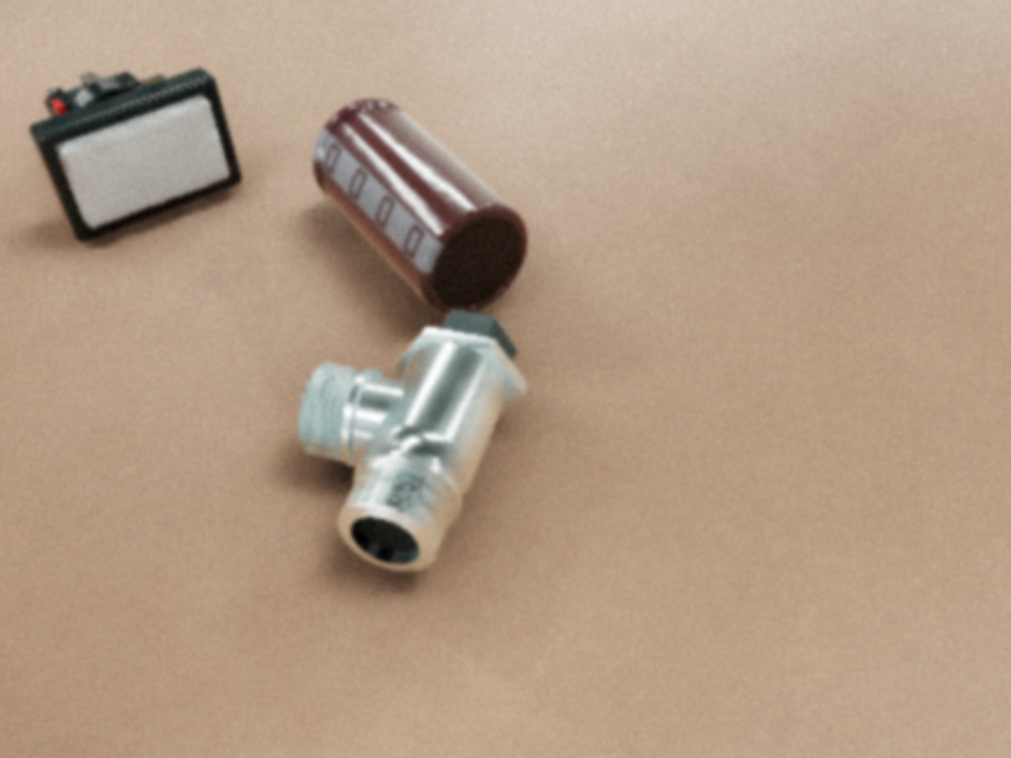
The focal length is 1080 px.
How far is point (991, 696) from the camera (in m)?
0.19
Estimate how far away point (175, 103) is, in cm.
28.9
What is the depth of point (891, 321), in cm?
25.9
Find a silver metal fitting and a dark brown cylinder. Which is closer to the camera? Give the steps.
Silver metal fitting: at (413, 436), depth ≈ 21.4 cm
Dark brown cylinder: at (383, 193), depth ≈ 26.3 cm
Compare the depths: 21.4 < 26.3
Answer: silver metal fitting
